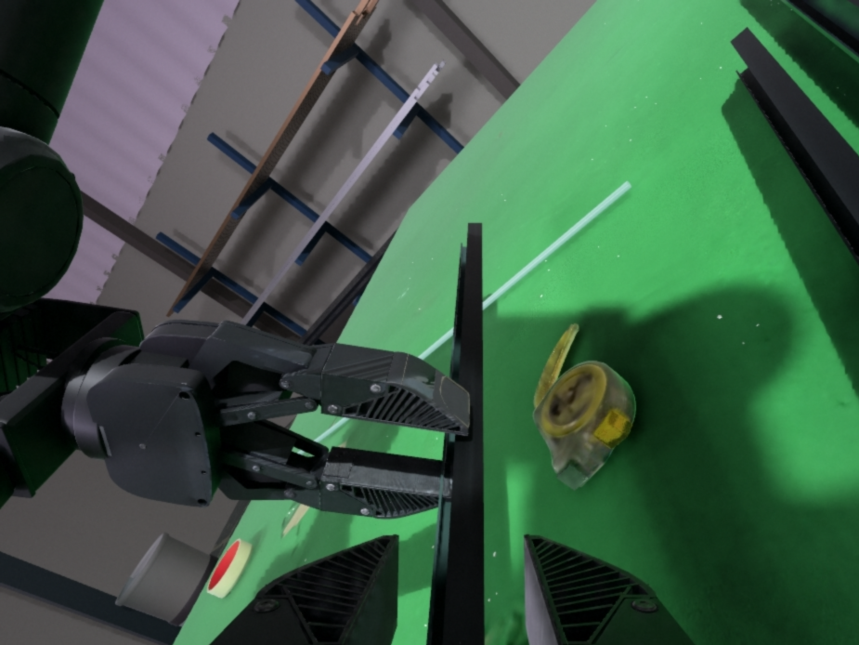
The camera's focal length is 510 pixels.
1. Within 40 mm, is the end effector aimed at the tape measure @ x=566, y=404?
no
2. the depth at the tape measure @ x=566, y=404?
314 mm
3. How far should you strafe to line up with the thin pale rod @ x=573, y=229?
102 mm to the right
4. Calculate the tool-frame translation, excluding approach, that aligns the gripper with the point at x=24, y=204.
173 mm to the left, 125 mm up
5. In the left-right direction, how far is the point at x=8, y=316 from the fingers?
232 mm to the left
6. What is the projected distance from the fingertips to the point at x=8, y=316 along the approach direction?
105 mm
7. Find the depth of the thin pale rod @ x=573, y=229.
514 mm
